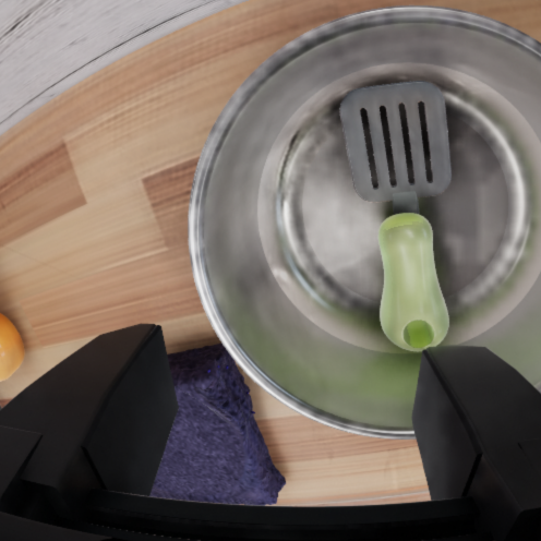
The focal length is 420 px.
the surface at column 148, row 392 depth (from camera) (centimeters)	7
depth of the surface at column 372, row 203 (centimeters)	14
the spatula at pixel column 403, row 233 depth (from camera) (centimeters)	12
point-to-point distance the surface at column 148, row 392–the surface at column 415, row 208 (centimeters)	10
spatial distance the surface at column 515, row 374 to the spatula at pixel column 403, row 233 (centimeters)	7
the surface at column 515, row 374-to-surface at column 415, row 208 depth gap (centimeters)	7
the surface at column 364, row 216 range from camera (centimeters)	14
